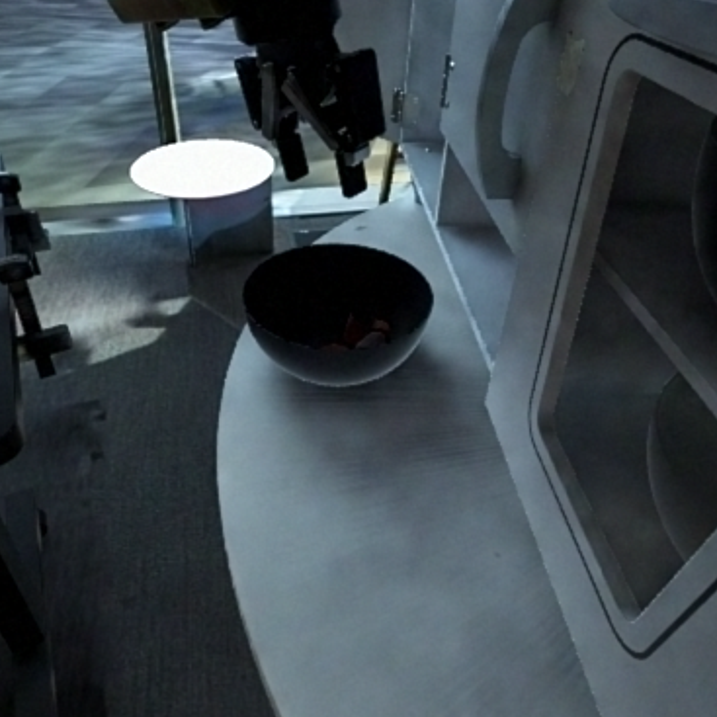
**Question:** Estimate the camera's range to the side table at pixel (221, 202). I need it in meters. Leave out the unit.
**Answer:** 1.9

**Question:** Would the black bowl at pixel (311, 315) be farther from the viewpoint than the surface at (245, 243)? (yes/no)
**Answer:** No.

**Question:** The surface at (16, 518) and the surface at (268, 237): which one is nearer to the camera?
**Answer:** surface at (16, 518)

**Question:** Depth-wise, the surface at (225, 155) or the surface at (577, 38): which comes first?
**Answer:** surface at (577, 38)

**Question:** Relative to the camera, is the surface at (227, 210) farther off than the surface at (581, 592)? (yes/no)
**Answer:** Yes.

